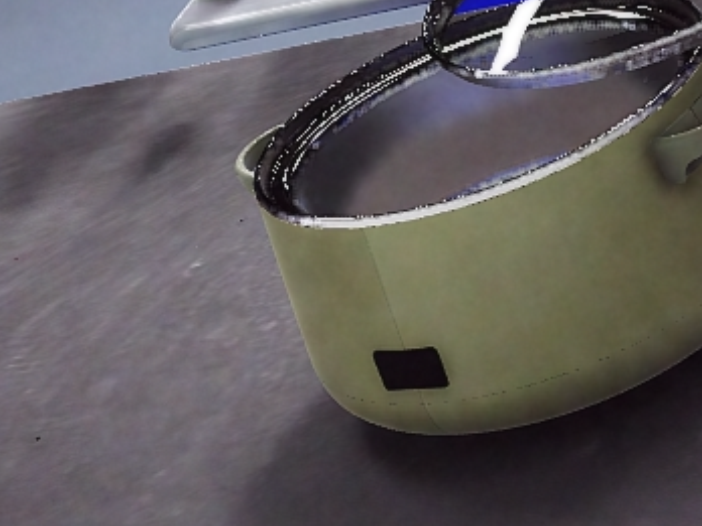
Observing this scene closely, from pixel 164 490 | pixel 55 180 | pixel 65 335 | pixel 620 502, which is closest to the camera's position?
pixel 620 502

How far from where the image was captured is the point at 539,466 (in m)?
2.043

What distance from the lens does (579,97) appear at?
220.8cm

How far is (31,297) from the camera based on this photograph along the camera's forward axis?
8.127 ft

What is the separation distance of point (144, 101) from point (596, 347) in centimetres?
73.3

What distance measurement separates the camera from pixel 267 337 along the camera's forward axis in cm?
230.0

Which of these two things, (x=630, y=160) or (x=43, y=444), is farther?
(x=43, y=444)

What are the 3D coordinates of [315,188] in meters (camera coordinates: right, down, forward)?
(-0.018, -0.038, 2.160)

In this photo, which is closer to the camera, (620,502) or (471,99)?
(620,502)

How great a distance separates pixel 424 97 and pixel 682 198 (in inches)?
8.61

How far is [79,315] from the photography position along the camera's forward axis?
7.956 ft

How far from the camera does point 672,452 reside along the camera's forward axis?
2.005 metres

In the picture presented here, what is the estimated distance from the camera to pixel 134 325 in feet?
7.817

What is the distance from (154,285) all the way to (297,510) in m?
0.358

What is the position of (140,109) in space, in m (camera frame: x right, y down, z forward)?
(-0.133, -0.097, 2.695)

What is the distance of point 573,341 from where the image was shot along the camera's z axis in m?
2.028

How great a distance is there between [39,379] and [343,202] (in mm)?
265

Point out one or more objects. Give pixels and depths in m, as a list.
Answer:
- clear glass lid (537,29): 2.067 m
- pale green electric pot (652,190): 2.026 m
